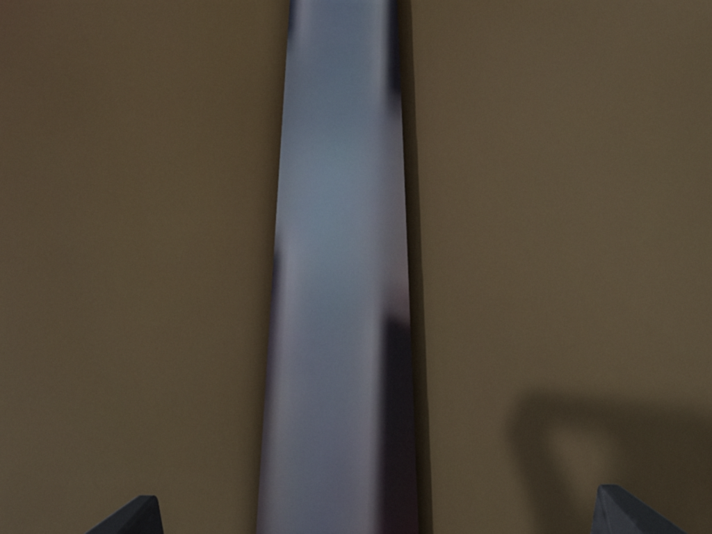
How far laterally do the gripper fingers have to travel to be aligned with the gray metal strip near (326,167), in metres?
left 0.019 metres
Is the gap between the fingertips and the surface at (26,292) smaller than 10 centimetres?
no
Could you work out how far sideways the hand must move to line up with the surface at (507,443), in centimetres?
right 4.1 centimetres
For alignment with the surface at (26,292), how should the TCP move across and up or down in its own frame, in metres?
left 0.121 metres and down 0.019 metres
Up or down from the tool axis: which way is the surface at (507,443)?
down
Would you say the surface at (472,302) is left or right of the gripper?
right
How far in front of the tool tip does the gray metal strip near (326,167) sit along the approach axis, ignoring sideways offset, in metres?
0.140 metres
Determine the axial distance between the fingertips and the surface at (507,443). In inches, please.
3.6 inches
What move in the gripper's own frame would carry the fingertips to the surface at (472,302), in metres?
right 0.031 metres, down 0.019 metres and forward 0.118 metres
